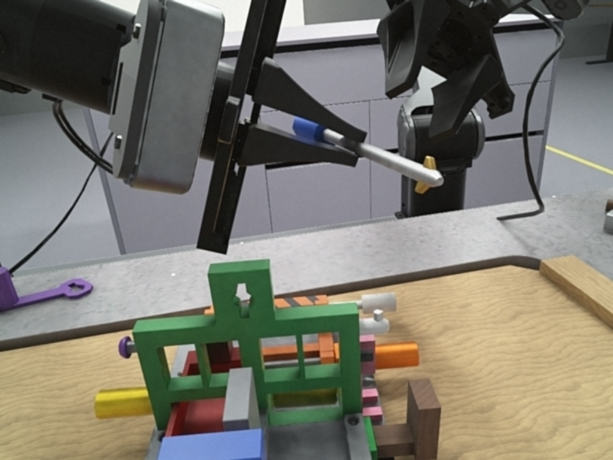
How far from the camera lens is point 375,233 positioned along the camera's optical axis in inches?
21.10

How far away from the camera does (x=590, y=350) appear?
355 millimetres

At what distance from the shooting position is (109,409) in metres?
0.289

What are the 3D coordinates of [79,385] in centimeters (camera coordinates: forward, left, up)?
(35.8, 16.6, -11.4)

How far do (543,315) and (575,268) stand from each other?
68 mm

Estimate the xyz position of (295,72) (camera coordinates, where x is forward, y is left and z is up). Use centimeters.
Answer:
(167.9, 3.8, 54.0)

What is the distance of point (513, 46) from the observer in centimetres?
179.6

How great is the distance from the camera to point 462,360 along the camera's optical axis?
0.354 meters

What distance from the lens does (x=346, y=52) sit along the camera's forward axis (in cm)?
168.5

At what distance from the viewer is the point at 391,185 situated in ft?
6.327

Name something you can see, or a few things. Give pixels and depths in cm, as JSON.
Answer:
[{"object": "brown t-shaped block", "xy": [423, 436], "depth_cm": 26.0}]

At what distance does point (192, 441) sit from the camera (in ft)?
0.443

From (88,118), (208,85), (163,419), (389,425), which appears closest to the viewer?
(208,85)

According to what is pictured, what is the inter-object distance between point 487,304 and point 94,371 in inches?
12.64

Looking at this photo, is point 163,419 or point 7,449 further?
point 7,449

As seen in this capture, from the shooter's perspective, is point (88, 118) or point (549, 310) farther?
point (88, 118)

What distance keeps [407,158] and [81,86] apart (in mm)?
428

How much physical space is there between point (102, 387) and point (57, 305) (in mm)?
129
